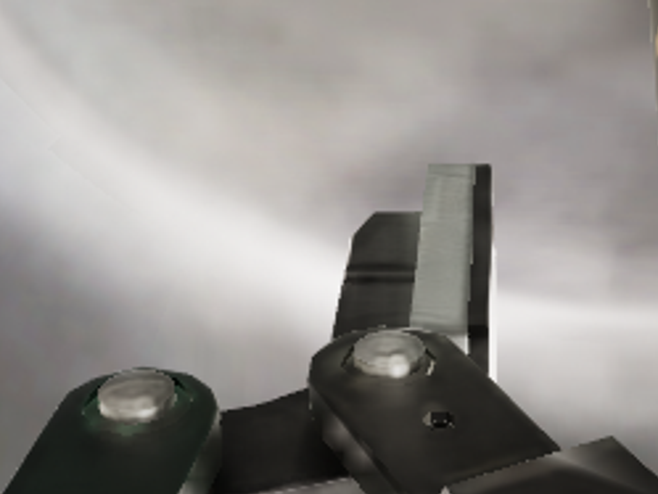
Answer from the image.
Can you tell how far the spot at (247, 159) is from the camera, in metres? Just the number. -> 0.251
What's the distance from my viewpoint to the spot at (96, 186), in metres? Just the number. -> 0.246
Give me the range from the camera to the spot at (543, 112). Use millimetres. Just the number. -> 237
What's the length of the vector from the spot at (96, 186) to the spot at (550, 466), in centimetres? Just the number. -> 15.6
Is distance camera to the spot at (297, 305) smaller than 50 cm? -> Yes
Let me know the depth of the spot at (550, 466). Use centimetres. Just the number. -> 9.9
